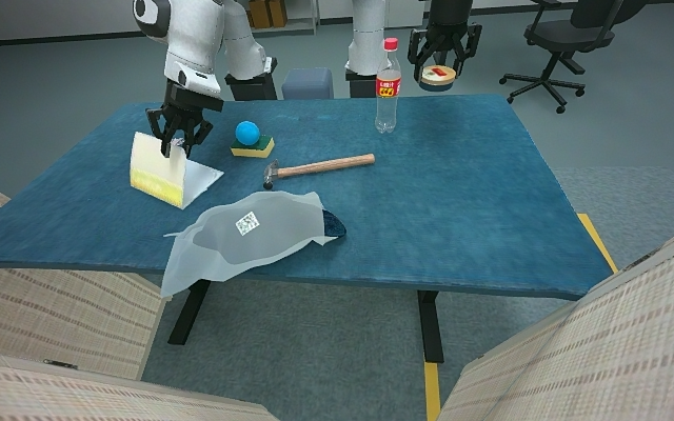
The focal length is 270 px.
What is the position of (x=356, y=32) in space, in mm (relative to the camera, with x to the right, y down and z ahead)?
(70, -637, 963)

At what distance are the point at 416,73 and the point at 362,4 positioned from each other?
18.80 inches

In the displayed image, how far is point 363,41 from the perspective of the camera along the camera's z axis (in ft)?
3.175

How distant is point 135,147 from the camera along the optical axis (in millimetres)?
708

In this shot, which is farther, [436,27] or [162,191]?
[162,191]

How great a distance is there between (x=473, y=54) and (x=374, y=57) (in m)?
0.514

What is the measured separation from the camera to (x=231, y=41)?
100.8cm

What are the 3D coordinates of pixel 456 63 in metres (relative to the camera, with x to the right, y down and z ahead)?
(0.264, -0.324, 0.595)

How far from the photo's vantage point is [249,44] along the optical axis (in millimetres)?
1034

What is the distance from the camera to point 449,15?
19.57 inches

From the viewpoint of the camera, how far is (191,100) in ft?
1.733

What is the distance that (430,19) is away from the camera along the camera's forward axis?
527 millimetres

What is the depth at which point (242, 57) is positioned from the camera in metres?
1.047

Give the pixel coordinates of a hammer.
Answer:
(272, 174)

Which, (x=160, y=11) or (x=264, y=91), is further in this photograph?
(x=264, y=91)

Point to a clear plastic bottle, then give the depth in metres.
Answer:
[383, 94], 0.712 metres

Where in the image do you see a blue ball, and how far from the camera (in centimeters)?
[251,131], 73.5 centimeters

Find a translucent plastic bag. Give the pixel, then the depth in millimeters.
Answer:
(262, 215), 537 millimeters

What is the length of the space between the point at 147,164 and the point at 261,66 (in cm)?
64.7

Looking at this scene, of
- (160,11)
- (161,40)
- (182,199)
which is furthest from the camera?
(182,199)

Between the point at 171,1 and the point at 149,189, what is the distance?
0.429 meters
